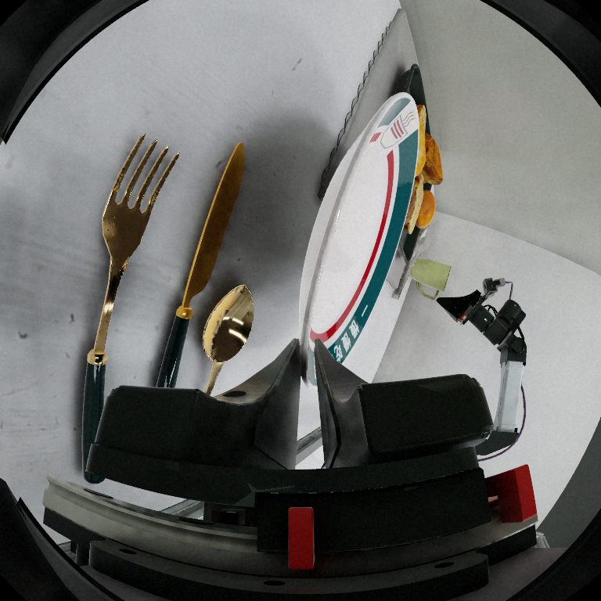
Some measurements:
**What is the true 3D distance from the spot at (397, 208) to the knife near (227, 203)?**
15.7cm

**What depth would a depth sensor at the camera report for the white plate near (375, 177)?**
17.8cm

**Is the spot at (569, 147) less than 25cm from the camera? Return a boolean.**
False

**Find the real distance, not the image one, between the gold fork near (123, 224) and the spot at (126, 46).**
8.6cm

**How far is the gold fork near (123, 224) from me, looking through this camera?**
10.7cm

